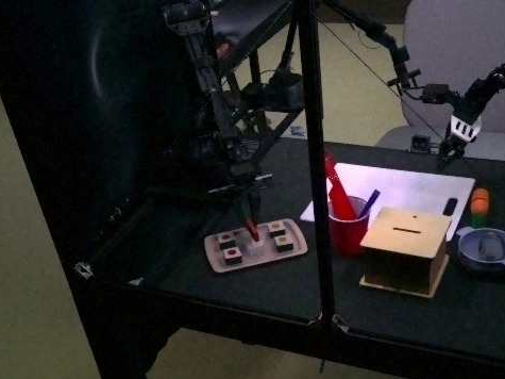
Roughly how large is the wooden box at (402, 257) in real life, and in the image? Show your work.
Actual size: about 18.3 cm
Edge pixels: (397, 295), (410, 210)
Size in pixels = sqrt((410 - 397)^2 + (295 - 210)^2) = 86 px
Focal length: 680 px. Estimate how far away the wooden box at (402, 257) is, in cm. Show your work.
Depth = focal length * actual size / size in pixels = 680 * 18.3 / 86 = 144.7 cm
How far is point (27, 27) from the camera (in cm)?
129.9
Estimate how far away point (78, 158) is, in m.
1.49
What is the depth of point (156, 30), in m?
1.74
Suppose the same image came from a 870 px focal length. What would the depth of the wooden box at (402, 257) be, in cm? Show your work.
Depth = focal length * actual size / size in pixels = 870 * 18.3 / 86 = 185.1 cm
